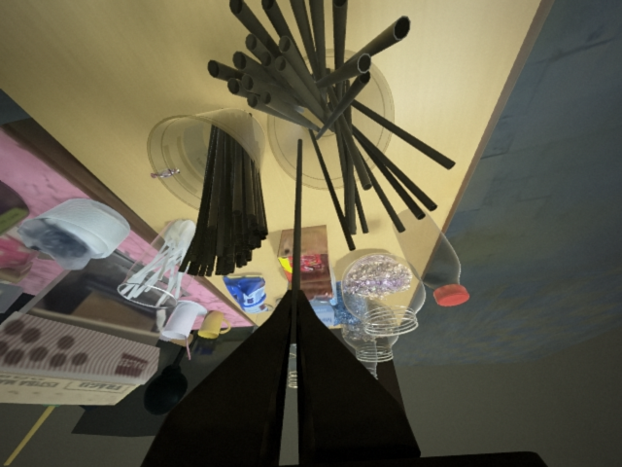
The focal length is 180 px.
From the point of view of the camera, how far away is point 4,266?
463mm

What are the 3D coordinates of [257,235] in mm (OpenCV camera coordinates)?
(-44, 2, 149)

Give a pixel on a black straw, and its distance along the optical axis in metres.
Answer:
(436, 156), 0.129 metres

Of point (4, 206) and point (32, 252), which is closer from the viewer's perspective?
point (4, 206)

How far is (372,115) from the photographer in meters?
0.164

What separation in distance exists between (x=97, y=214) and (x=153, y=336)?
311mm

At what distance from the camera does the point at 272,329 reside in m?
0.065

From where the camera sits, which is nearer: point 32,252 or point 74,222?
point 74,222

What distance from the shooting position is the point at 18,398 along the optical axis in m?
0.332

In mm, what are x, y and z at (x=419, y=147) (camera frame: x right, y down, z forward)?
(81, -64, 137)

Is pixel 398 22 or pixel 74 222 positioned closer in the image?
pixel 398 22

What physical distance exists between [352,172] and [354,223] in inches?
2.08

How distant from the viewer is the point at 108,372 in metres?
0.364

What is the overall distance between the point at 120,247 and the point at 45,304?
15.3 centimetres

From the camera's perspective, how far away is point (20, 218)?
1.196 feet

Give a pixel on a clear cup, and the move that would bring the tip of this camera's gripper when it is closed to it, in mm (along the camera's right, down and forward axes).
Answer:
(186, 142), offset (-140, -148, 109)

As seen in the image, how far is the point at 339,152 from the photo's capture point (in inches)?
7.53

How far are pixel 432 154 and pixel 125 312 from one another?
2.152 feet

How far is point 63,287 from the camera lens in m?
0.377
